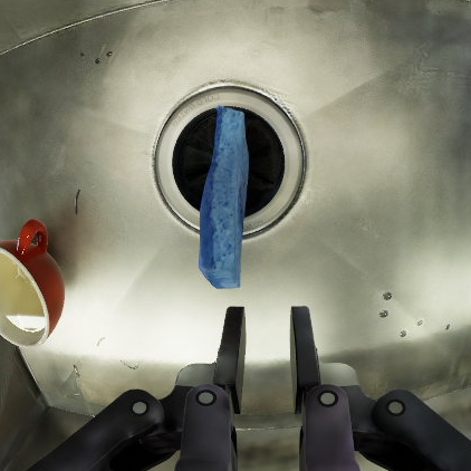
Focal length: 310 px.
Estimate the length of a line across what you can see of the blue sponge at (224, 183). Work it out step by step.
Physical span ≈ 11.9 cm
Opposite edges: (216, 289), (230, 108)
Apparent span = sqrt((230 - 216)^2 + (289 - 108)^2) = 182 px
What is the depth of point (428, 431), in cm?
5.6
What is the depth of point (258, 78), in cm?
22.4
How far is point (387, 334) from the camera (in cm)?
25.6
